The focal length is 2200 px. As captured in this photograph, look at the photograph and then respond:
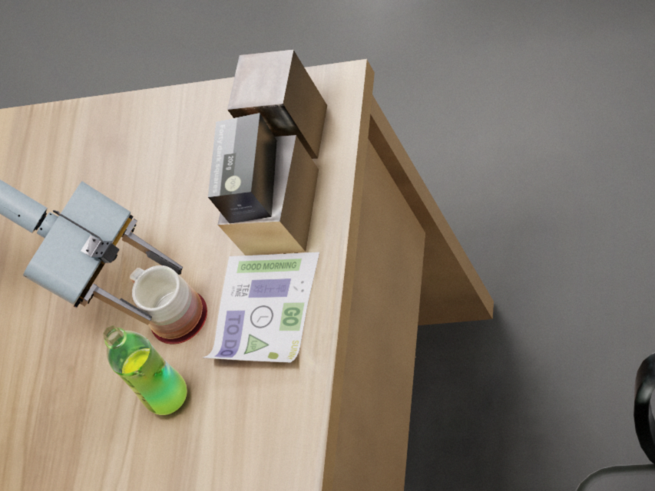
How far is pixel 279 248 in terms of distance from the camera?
3.156 metres

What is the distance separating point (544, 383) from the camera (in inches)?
148.49

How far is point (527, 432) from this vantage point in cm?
373.5

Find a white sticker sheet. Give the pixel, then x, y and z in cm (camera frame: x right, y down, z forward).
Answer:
(262, 286), at (-9.3, 5.9, 315.0)

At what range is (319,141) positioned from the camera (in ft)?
10.641

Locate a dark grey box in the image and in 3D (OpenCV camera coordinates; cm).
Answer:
(242, 173), at (-11.8, -10.1, 305.5)

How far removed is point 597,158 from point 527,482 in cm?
63.9

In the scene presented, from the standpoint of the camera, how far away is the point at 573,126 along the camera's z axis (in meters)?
4.021

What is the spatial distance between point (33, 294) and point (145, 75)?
1.232 metres

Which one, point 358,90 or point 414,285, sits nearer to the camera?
point 358,90

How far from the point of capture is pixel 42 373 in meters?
3.210

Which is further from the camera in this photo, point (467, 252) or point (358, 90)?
point (467, 252)

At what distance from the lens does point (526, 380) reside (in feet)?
12.421

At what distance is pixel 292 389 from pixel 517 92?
1.231m

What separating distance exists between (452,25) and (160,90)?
3.230 ft

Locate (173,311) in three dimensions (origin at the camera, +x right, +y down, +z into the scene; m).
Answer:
(-0.217, 0.092, 3.094)

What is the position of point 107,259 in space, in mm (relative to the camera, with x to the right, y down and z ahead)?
(-305, 20, 3058)

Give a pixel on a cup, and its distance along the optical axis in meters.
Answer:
(169, 298), 3.178 meters

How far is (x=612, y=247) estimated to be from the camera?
3.862 metres

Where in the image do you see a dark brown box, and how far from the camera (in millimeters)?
(288, 188), 3113 millimeters

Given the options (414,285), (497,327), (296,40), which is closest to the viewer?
(414,285)

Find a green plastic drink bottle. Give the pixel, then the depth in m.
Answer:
(148, 365), 2.991 m
